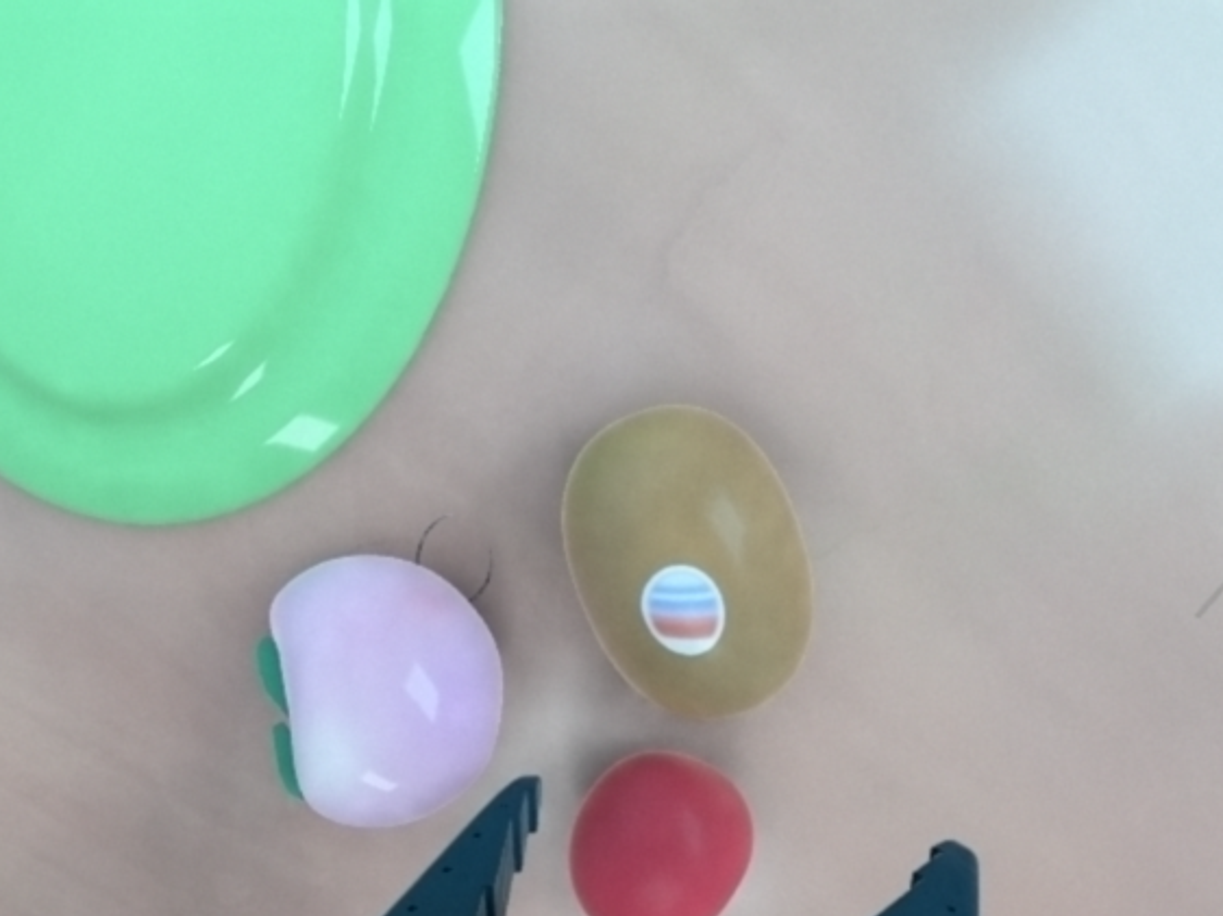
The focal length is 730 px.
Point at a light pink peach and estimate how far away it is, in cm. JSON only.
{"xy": [401, 682], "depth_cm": 16.2}
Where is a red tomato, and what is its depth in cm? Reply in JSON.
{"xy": [653, 862], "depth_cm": 17.7}
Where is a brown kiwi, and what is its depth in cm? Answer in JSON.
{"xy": [686, 505], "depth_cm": 15.1}
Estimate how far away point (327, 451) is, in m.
0.196
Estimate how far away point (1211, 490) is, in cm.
21.3
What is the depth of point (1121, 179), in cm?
19.4
